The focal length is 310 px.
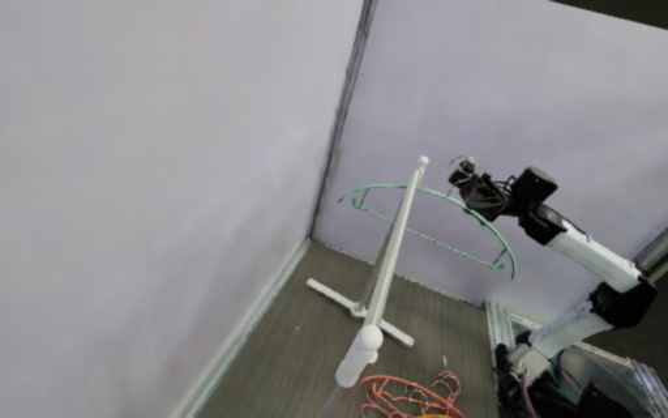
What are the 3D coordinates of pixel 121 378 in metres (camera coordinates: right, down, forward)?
(-0.302, 0.241, 0.438)

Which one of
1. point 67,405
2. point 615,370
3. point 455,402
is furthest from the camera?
point 615,370

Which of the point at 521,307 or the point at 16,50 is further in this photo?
the point at 521,307

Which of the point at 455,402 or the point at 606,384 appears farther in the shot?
the point at 455,402

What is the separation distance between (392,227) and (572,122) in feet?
1.905

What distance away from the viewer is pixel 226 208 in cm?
54.2

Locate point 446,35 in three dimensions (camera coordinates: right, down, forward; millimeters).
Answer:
(303, -464, 826)

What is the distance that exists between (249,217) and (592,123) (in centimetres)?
92.0

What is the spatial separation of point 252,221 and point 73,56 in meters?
0.470

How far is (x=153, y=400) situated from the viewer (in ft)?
1.814

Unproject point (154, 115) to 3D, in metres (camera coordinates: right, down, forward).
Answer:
(-0.186, -0.097, 0.319)

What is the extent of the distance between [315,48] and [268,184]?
304 millimetres

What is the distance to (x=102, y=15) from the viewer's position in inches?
9.33

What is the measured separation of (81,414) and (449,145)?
996 millimetres

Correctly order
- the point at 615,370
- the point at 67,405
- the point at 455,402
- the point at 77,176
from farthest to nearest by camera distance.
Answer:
the point at 615,370
the point at 455,402
the point at 67,405
the point at 77,176

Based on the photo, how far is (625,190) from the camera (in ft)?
2.862

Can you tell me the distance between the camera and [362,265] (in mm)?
1180

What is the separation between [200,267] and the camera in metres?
0.532

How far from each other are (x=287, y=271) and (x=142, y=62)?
88.0 centimetres

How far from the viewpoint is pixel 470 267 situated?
1139 mm

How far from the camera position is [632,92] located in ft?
2.517

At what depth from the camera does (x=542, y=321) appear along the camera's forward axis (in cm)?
115.9

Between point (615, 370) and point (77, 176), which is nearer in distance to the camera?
point (77, 176)
